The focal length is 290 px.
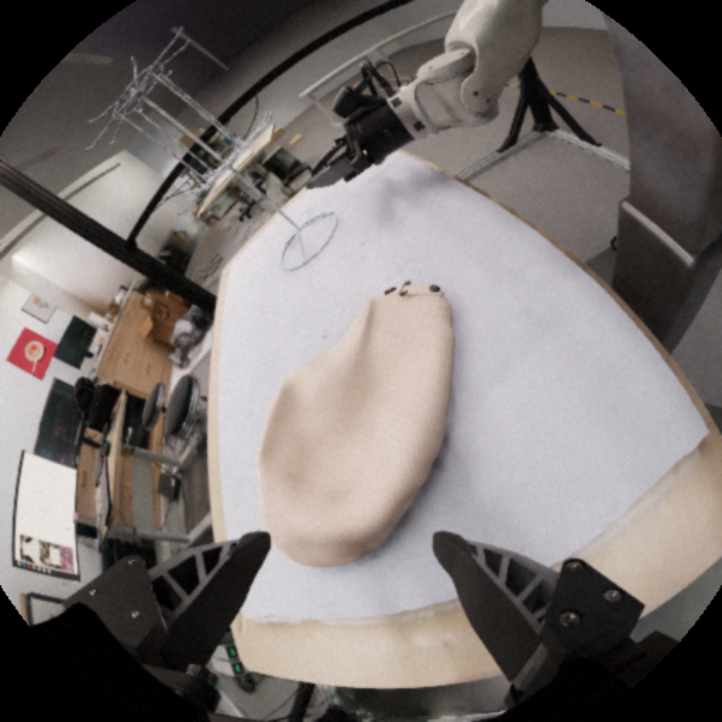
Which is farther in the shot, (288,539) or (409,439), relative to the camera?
(288,539)

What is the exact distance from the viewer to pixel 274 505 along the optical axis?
223mm

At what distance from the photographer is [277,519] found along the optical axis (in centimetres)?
21.6

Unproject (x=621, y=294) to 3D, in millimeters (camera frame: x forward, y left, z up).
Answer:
(287, -362, 93)

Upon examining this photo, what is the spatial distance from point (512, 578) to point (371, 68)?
45.1cm

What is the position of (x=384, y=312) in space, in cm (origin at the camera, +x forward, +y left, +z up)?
(27.0, -2.2, 4.5)

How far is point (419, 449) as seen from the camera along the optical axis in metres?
0.179

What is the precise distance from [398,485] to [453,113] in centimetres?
40.9

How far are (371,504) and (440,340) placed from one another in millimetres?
136

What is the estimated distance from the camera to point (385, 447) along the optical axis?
192 mm

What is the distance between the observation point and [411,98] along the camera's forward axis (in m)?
0.243

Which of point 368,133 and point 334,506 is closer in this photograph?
point 334,506

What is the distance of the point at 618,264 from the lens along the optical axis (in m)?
0.259

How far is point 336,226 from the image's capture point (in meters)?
0.451

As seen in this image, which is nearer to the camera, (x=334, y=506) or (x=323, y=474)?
(x=334, y=506)

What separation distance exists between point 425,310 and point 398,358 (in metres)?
0.048

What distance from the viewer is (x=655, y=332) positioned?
0.237 metres
